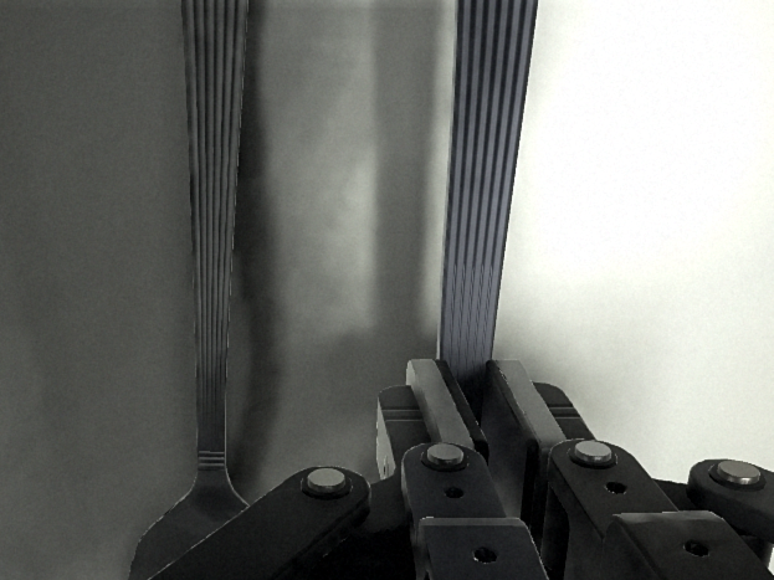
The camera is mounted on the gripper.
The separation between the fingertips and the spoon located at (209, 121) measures 76 mm.
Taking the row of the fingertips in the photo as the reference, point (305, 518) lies below it.
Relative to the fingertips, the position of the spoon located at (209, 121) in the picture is higher.
